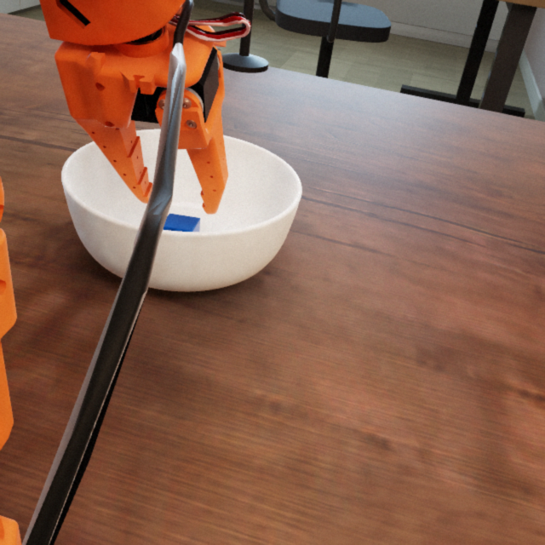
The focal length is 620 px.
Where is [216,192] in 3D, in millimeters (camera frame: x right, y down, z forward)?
(-29, -42, 325)

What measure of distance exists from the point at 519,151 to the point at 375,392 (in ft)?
1.334

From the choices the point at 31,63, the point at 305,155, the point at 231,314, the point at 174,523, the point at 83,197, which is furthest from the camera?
the point at 31,63

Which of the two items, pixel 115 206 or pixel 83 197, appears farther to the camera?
pixel 115 206

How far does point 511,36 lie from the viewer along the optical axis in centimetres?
187.6

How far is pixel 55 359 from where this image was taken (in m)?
0.294

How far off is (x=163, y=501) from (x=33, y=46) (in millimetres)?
624

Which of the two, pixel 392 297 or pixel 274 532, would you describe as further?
pixel 392 297

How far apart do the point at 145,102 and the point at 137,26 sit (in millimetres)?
36

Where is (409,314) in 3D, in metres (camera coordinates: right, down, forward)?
(0.079, 0.025, 0.360)

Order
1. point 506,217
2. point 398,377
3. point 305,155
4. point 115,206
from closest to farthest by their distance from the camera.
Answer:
point 398,377 < point 115,206 < point 506,217 < point 305,155

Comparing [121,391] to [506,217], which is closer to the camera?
[121,391]

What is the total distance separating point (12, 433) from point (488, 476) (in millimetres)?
203

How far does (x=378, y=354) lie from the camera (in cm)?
32.7

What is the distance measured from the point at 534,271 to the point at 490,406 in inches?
5.93

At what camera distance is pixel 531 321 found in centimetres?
37.0

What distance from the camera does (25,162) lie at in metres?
0.462

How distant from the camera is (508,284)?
1.315 ft

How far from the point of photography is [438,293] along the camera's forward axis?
0.382 metres

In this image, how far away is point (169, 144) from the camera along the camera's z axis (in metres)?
0.127

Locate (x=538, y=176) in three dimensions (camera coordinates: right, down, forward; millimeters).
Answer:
(242, -87, 563)

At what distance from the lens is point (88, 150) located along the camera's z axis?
0.369 meters

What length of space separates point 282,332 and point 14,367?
13.4 centimetres
